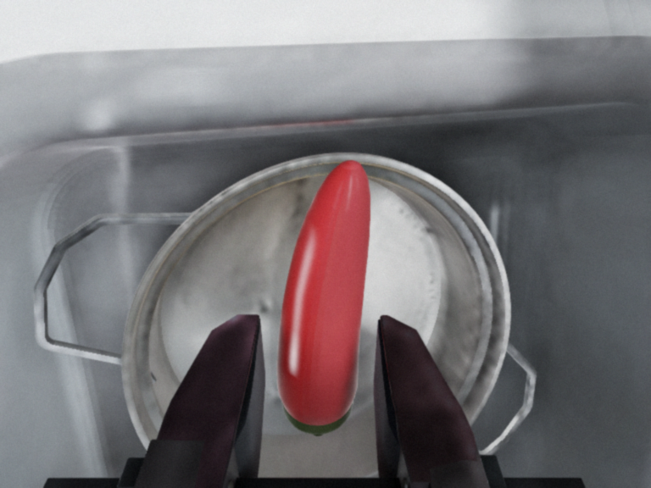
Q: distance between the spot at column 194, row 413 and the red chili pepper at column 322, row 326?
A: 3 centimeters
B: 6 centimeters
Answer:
A
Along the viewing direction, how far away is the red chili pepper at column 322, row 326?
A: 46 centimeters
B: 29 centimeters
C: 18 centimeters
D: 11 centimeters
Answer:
D
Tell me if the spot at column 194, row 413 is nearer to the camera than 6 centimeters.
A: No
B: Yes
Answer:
A
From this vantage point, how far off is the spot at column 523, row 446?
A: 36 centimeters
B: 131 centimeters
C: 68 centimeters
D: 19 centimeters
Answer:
D
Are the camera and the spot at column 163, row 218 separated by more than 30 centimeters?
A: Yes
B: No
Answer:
B
